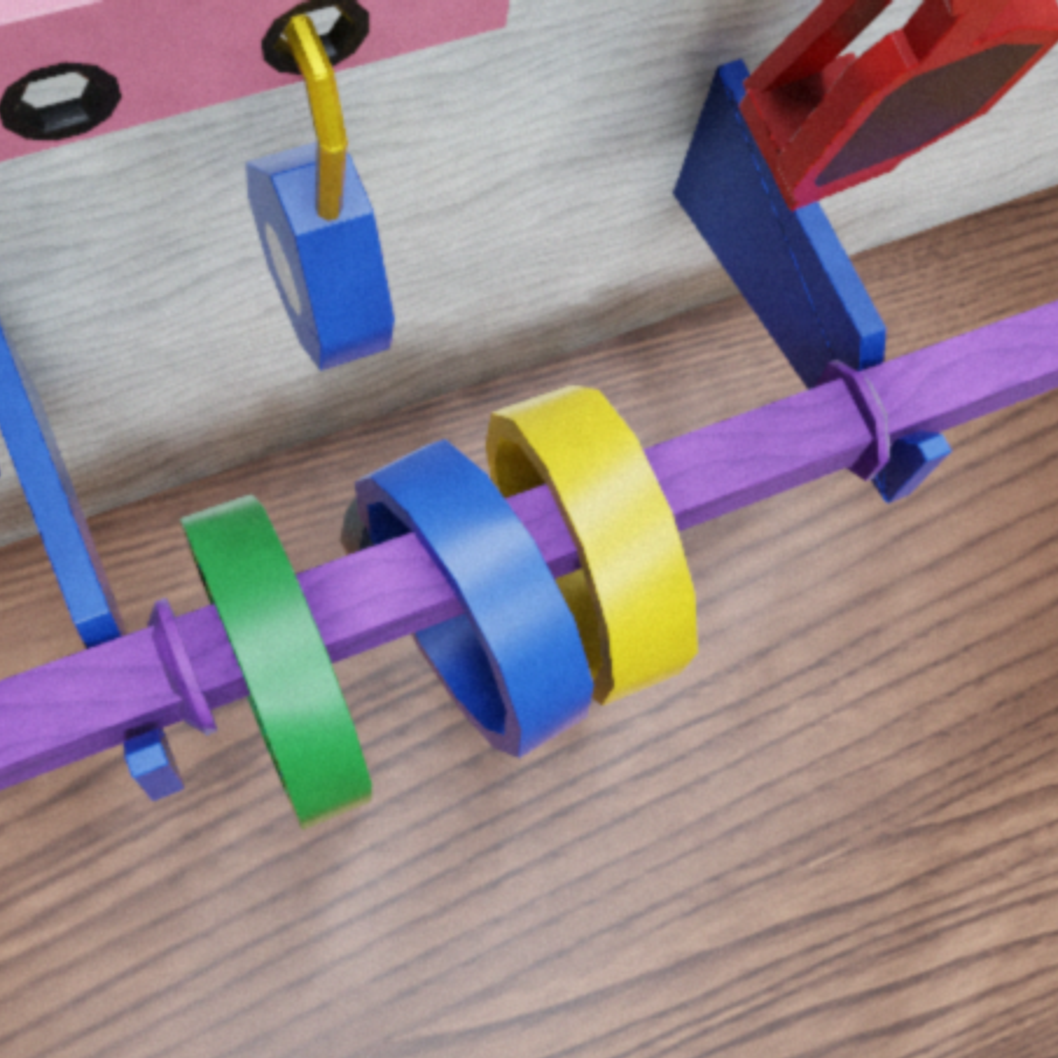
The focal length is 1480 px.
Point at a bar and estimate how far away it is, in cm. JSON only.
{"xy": [711, 484], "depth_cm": 27.7}
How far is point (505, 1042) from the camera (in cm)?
35.3
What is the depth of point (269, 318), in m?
0.32
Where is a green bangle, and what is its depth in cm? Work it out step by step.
Location: (318, 729)
Endpoints: (220, 504), (340, 812)
Span in pixels = √((340 − 220)² + (812 − 504)²) = 331 px
True span ≈ 5.9 cm
Distance = focal length × true span / span in pixels = 1480 × 5.9 / 331 = 26.4 cm
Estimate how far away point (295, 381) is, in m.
0.35
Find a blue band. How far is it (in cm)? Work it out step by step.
Location: (517, 671)
Endpoints: (382, 467), (570, 726)
Span in pixels = √((570 − 382)² + (726 − 467)²) = 320 px
True span ≈ 5.9 cm
Distance = focal length × true span / span in pixels = 1480 × 5.9 / 320 = 27.3 cm
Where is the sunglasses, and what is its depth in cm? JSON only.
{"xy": [933, 57], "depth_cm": 20.8}
